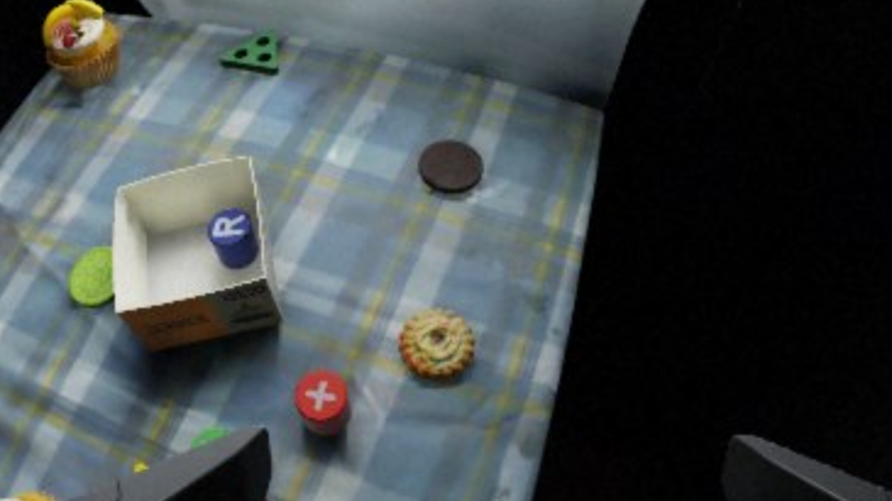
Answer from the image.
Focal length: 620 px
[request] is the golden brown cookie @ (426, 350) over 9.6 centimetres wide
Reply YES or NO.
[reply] NO.
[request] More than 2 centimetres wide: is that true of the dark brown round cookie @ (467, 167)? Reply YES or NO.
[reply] YES.
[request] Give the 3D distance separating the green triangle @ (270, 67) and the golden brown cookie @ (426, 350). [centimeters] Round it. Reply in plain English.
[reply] The real-world distance between the green triangle @ (270, 67) and the golden brown cookie @ (426, 350) is approximately 27 centimetres.
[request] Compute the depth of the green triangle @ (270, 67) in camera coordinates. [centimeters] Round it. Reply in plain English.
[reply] The green triangle @ (270, 67) appears at a camera distance of 45 centimetres.
